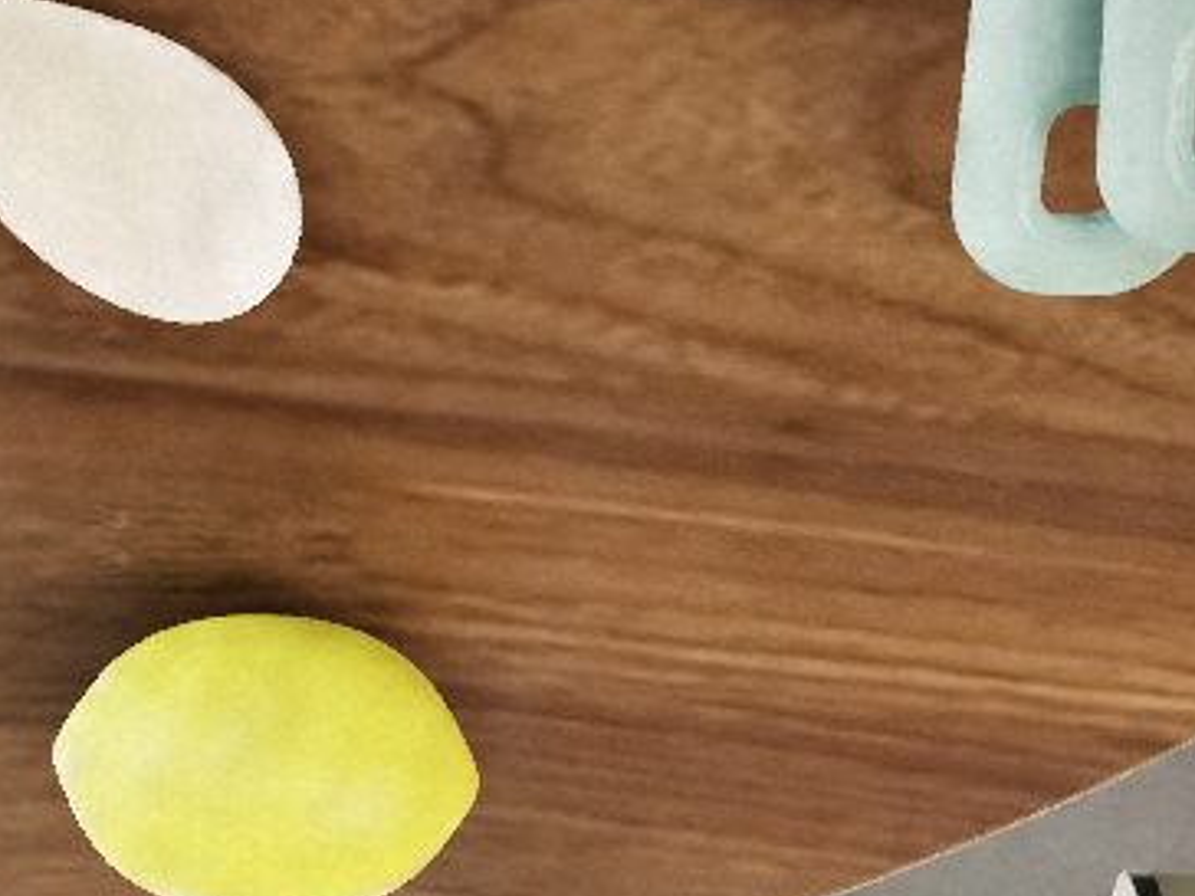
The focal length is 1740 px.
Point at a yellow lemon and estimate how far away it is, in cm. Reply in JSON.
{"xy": [375, 763], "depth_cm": 25.1}
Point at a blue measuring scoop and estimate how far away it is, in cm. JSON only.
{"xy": [1144, 159], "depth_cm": 13.7}
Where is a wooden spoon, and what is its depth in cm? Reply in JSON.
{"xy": [211, 195], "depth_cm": 22.5}
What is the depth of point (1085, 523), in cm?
26.3
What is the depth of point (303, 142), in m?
0.225
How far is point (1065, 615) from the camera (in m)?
0.275
